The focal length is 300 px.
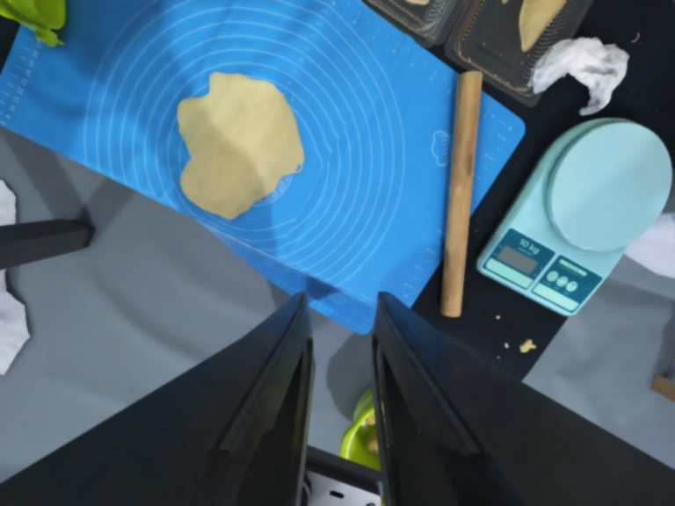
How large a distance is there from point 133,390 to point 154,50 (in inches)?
24.25

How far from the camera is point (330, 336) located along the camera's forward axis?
0.62m

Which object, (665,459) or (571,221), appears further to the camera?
(665,459)

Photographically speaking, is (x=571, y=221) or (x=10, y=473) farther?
(x=10, y=473)

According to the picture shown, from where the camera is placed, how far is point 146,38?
305mm

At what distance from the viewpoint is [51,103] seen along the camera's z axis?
12.27 inches

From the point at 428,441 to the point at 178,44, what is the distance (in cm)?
40.0

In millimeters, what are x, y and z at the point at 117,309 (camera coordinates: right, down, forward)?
(-422, 109, 569)

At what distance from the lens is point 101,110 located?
0.32m

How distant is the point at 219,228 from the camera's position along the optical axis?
0.35m

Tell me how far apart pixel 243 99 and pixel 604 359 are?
2.988 ft

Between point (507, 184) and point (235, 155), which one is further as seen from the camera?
point (507, 184)

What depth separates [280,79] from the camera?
0.32 metres

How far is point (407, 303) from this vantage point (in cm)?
38.5

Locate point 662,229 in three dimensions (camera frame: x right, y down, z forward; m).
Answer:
(0.449, -0.032, 0.410)

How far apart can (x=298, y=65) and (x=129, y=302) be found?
0.54 metres

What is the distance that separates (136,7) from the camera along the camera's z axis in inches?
11.78
